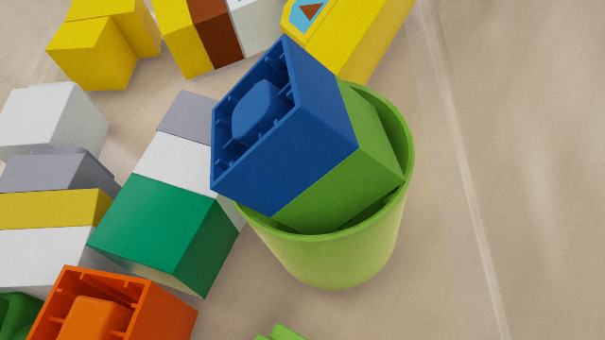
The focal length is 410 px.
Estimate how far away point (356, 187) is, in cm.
10.5
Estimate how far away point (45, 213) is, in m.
0.153
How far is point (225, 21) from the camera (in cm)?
20.5
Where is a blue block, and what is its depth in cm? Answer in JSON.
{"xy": [282, 133], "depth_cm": 8.9}
